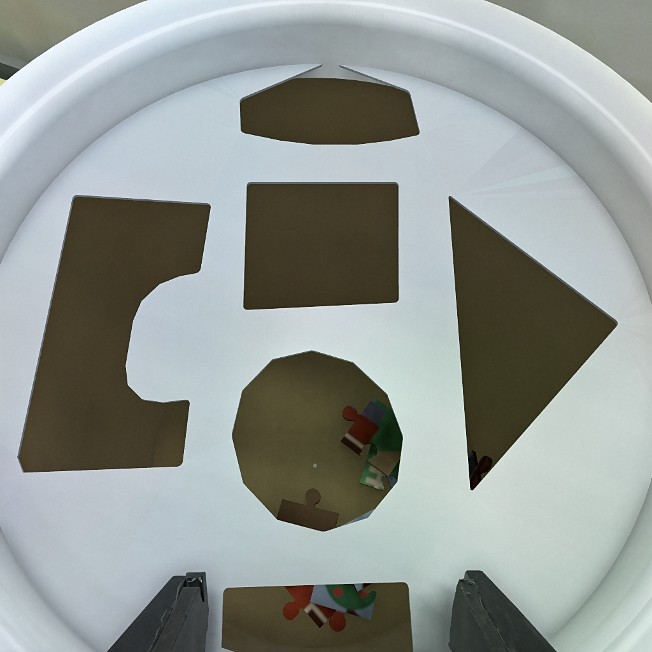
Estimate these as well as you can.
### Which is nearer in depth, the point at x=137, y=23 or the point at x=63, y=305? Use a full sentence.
Of the point at x=63, y=305 and the point at x=137, y=23, the one nearer the lens is the point at x=137, y=23.

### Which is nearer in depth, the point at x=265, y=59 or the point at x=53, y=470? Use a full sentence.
Of the point at x=53, y=470 and the point at x=265, y=59, the one nearer the lens is the point at x=265, y=59.

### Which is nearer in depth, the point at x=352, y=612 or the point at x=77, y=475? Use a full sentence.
Of the point at x=77, y=475 and the point at x=352, y=612, the one nearer the lens is the point at x=77, y=475.

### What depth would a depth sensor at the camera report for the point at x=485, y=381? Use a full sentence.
The depth at the point at x=485, y=381 is 27.9 centimetres.

